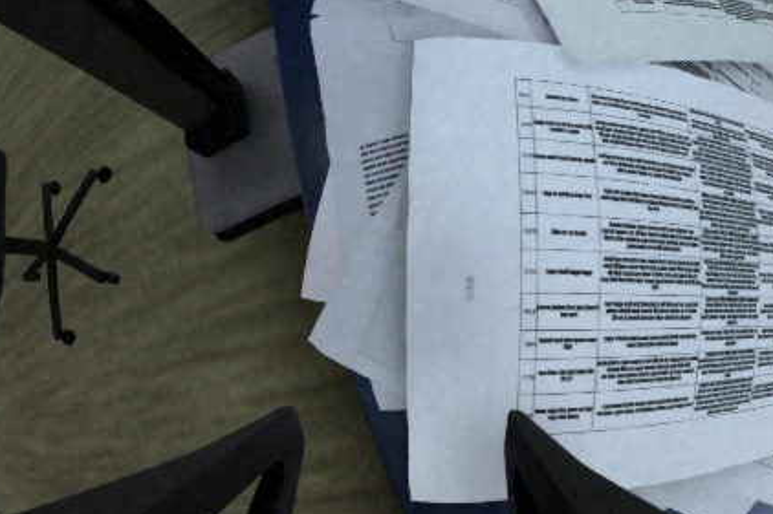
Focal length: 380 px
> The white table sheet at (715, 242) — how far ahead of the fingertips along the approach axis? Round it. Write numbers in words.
eight centimetres
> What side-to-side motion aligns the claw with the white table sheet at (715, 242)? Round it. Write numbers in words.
fourteen centimetres right
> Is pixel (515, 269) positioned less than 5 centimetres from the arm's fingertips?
no
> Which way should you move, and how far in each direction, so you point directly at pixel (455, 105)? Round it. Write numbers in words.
two centimetres right, nine centimetres up
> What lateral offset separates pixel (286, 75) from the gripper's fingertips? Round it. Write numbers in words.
seven centimetres left
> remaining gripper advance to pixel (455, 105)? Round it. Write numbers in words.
ten centimetres
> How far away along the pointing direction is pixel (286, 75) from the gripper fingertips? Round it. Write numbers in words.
twelve centimetres
